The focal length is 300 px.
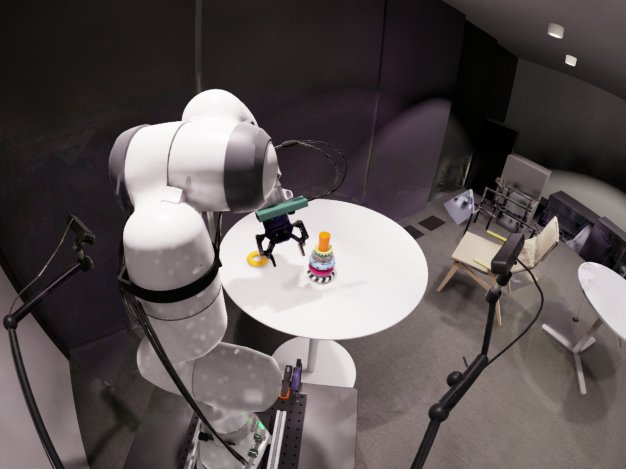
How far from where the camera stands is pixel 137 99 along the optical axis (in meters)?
1.270

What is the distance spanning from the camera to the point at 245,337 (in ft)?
6.753

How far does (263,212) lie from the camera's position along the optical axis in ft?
2.384

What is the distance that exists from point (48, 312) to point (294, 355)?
1826mm

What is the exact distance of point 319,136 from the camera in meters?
2.167

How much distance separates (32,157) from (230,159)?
161.7 cm

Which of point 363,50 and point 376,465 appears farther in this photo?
point 363,50

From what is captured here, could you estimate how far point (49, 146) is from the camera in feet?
3.487

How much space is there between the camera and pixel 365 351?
2.029 m

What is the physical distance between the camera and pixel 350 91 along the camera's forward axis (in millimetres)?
2104

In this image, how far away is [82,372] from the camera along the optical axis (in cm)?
154.1

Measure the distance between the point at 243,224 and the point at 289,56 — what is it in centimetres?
115.5

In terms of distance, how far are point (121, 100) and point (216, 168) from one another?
1.454 m

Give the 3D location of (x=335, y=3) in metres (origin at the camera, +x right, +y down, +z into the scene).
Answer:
(0.154, -1.599, 1.599)

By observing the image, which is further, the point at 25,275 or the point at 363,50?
the point at 363,50

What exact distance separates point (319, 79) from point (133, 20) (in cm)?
129.1

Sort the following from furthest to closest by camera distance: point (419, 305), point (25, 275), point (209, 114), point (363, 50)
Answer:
point (419, 305)
point (363, 50)
point (25, 275)
point (209, 114)

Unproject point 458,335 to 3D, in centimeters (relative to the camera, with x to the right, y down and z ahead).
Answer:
(121.5, 84.4, 216.4)

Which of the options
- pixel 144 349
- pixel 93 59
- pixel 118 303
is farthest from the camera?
pixel 118 303

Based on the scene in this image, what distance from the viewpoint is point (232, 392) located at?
37.5 centimetres

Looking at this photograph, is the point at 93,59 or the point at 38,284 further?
the point at 38,284

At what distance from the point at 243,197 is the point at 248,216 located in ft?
3.828

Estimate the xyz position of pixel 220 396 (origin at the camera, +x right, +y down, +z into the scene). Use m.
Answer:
(-0.136, 0.241, 0.377)
